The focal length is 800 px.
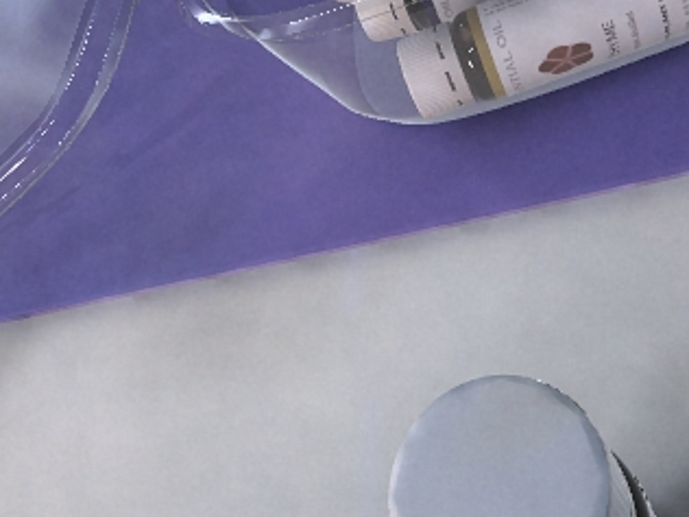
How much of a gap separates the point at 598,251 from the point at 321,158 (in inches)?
3.19

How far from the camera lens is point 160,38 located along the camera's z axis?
281mm

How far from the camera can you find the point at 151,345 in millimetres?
210

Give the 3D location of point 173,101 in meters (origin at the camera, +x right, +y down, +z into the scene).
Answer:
(-0.054, -0.050, 0.258)

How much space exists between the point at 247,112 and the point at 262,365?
0.273ft

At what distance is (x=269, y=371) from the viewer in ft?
0.624

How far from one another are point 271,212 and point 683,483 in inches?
4.68

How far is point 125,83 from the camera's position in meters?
0.274

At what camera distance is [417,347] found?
0.176m

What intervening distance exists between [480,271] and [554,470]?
0.358 ft

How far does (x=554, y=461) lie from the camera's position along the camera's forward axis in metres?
0.072

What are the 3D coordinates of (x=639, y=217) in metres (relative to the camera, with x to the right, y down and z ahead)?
(0.065, -0.009, 0.169)

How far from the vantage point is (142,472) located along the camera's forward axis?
0.191 meters

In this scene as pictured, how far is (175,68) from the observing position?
267 millimetres

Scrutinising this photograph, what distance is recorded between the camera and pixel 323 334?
18.9 centimetres

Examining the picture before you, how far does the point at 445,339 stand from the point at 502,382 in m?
0.097

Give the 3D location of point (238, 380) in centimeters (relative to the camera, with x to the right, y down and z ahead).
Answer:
(-2.3, 2.7, 19.3)

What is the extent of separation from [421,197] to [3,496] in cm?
12.0
